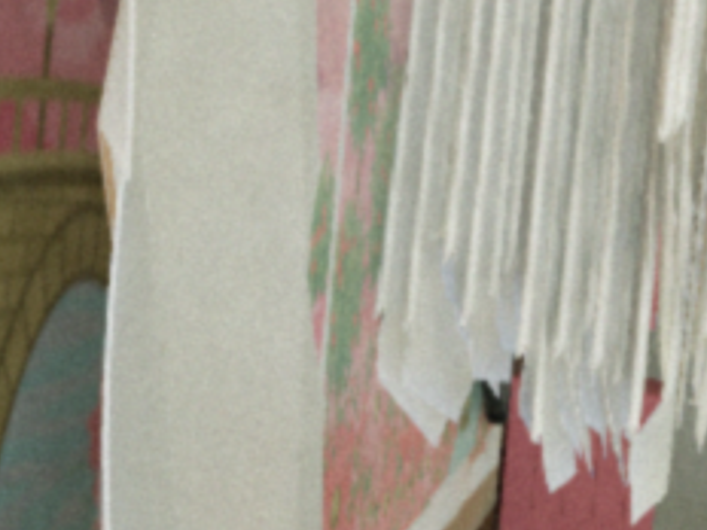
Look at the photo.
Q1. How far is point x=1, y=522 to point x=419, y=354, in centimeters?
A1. 30.8 centimeters

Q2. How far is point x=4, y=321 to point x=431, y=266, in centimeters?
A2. 30.6 centimeters

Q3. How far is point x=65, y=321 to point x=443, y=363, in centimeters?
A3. 34.6 centimeters

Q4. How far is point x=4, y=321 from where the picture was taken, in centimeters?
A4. 22.0 centimeters

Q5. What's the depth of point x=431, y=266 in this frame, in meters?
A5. 0.519 meters

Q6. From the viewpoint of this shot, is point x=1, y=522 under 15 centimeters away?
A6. no

